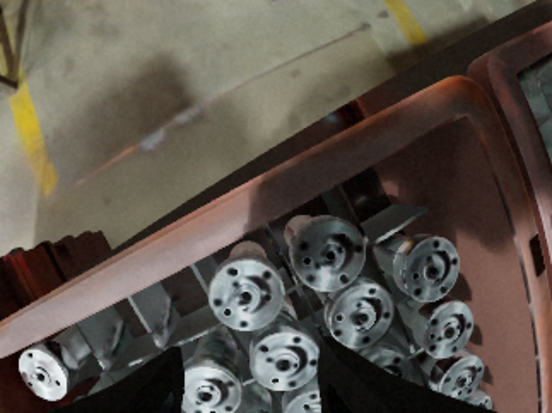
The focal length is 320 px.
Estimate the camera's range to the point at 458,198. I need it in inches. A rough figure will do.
about 6 inches
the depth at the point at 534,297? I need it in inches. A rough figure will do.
about 5 inches
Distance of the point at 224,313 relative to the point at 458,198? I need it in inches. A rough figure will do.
about 5 inches
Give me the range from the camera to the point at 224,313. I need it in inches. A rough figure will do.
about 6 inches
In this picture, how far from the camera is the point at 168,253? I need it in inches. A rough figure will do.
about 4 inches
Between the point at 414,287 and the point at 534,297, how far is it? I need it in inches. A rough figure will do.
about 3 inches
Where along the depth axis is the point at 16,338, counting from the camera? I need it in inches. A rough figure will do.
about 4 inches
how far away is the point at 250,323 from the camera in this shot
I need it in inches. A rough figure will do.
about 6 inches
